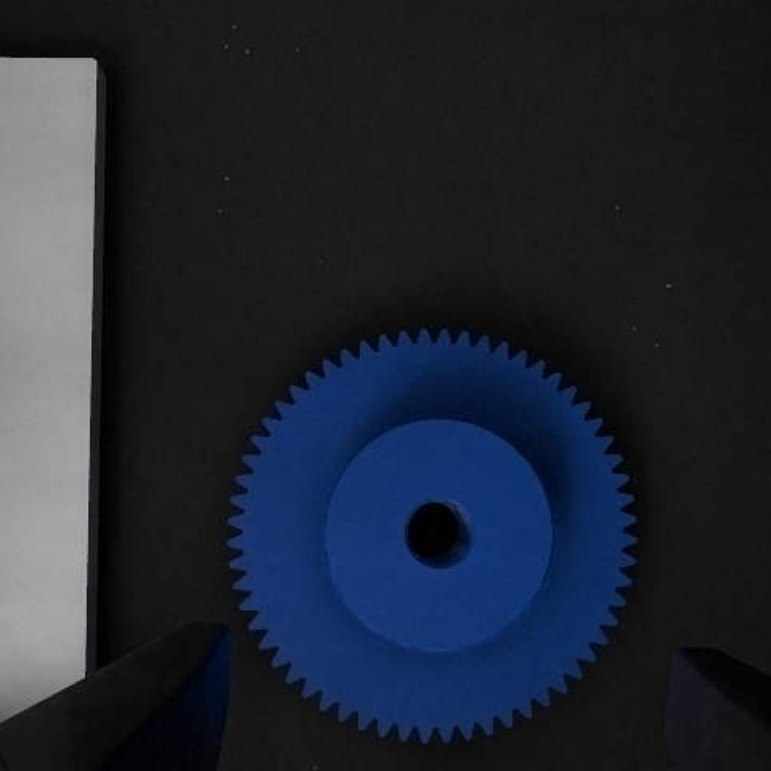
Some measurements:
Q: Can you estimate how wide the blue large disc actually is?
[A] 2.8 centimetres
[B] 6.0 centimetres
A: B
